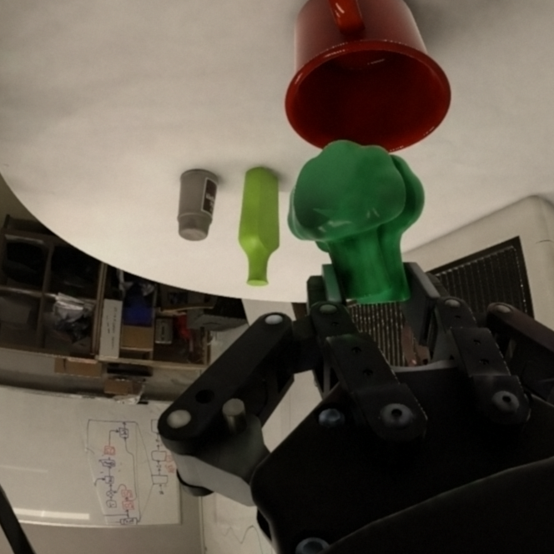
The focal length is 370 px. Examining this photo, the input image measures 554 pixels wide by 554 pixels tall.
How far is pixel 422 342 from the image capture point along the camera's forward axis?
136mm

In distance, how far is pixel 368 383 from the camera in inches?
3.20

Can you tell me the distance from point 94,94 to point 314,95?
187 millimetres

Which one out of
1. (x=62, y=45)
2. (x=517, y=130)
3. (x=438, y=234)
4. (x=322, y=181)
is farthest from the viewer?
(x=438, y=234)

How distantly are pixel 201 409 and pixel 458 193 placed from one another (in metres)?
0.426

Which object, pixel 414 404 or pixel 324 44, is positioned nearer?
pixel 414 404

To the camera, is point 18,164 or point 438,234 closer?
point 18,164

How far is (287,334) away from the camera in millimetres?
113

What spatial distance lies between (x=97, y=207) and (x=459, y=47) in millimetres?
448

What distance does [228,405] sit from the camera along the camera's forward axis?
8.4 cm

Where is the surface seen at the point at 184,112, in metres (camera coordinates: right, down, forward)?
(-0.081, -0.142, 0.296)

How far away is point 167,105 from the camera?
0.287 metres

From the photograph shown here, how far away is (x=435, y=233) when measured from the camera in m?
0.522

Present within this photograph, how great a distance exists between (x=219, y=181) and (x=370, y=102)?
0.697ft

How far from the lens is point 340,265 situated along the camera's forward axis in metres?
0.152

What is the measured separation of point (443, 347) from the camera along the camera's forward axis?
0.106 meters

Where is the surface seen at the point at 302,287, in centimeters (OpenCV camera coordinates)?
(5.4, 2.2, 79.5)
